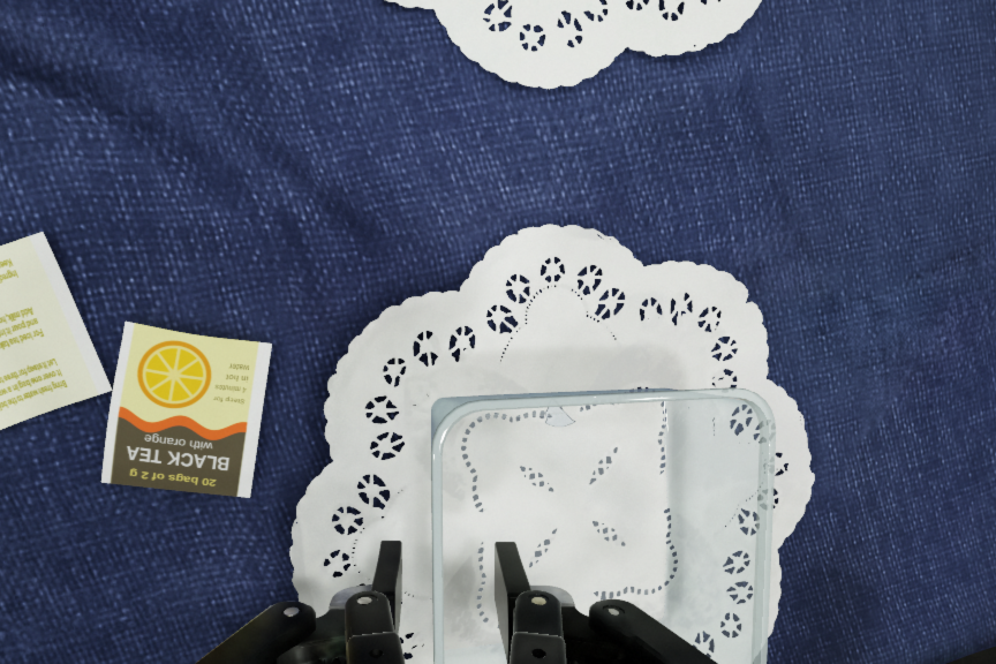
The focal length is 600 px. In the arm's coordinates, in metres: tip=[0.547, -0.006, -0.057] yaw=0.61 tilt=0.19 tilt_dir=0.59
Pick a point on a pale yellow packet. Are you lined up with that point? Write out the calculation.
Pale yellow packet: pixel (23, 318)
Spot straight below the gripper: (438, 547)
Gap right in the image: about -0.151 m
Gap up in the image: about 0.086 m
Image right, in the arm's axes = (cos(yaw), sin(yaw)) = (cos(0.61), sin(0.61)) = (0.820, 0.573)
Image up, in the arm's axes = (-sin(yaw), cos(yaw)) = (-0.573, 0.820)
Move = gap right * image right + gap up * image up = -0.151 * (0.820, 0.573) + 0.086 * (-0.573, 0.820) = (-0.173, -0.016) m
Goal = tip + move = (0.547, -0.006) + (-0.173, -0.016) = (0.374, -0.022) m
Length of the move = sqrt((-0.173)^2 + (-0.016)^2) = 0.174 m
Lined up (within 0.02 m)? 0.174 >= 0.02, so no
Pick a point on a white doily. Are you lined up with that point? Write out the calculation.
White doily: pixel (567, 70)
Spot straight below the gripper: (438, 547)
Gap right in the image: about 0.064 m
Gap up in the image: about 0.189 m
Image right, in the arm's axes = (cos(yaw), sin(yaw)) = (cos(0.61), sin(0.61)) = (0.820, 0.573)
Image up, in the arm's axes = (-sin(yaw), cos(yaw)) = (-0.573, 0.820)
Move = gap right * image right + gap up * image up = 0.064 * (0.820, 0.573) + 0.189 * (-0.573, 0.820) = (-0.056, 0.192) m
Goal = tip + move = (0.547, -0.006) + (-0.056, 0.192) = (0.491, 0.186) m
Length of the move = sqrt((-0.056)^2 + 0.192^2) = 0.200 m
Lined up (within 0.02 m)? 0.200 >= 0.02, so no
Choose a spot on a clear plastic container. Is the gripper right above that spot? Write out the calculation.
Clear plastic container: pixel (702, 546)
Spot straight below the gripper: (438, 547)
Gap right in the image: about 0.121 m
Gap up in the image: about -0.017 m
Image right, in the arm's axes = (cos(yaw), sin(yaw)) = (cos(0.61), sin(0.61)) = (0.820, 0.573)
Image up, in the arm's axes = (-sin(yaw), cos(yaw)) = (-0.573, 0.820)
Move = gap right * image right + gap up * image up = 0.121 * (0.820, 0.573) + (-0.017) * (-0.573, 0.820) = (0.109, 0.055) m
Goal = tip + move = (0.547, -0.006) + (0.109, 0.055) = (0.656, 0.049) m
Length of the move = sqrt(0.109^2 + 0.055^2) = 0.122 m
Lined up (within 0.02 m)? 0.122 >= 0.02, so no
